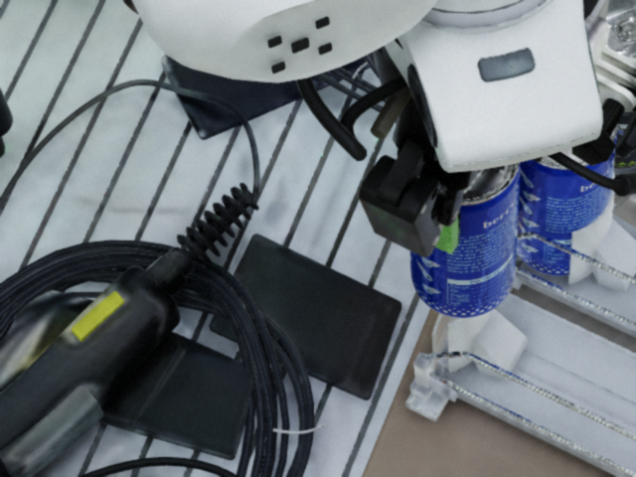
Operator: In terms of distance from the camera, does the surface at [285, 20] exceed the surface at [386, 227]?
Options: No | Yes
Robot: No
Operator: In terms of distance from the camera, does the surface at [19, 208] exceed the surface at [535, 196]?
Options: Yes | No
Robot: Yes
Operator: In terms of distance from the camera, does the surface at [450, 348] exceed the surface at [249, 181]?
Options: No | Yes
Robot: No
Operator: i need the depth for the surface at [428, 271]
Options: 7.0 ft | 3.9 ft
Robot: 3.9 ft
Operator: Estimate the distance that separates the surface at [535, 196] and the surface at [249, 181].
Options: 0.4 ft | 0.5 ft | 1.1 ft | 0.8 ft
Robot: 1.1 ft
